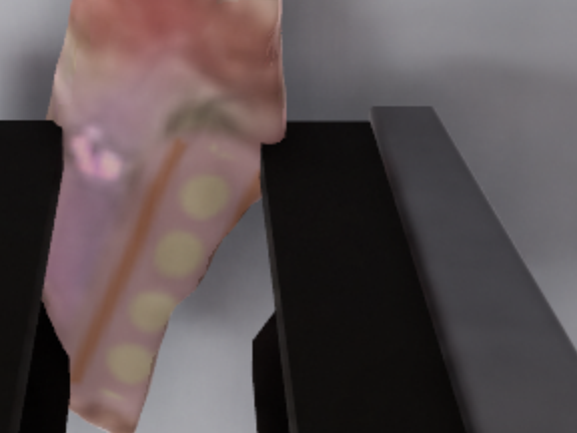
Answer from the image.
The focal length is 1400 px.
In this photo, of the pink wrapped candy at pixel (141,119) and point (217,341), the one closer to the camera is the pink wrapped candy at pixel (141,119).
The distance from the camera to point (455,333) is 7.0 centimetres.
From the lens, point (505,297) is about 7.3 centimetres away.
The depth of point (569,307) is 11.8 centimetres.
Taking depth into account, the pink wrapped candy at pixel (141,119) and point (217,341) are 3.2 centimetres apart.
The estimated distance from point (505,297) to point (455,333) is 0.5 centimetres.
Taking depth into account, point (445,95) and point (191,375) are 3.2 centimetres apart.
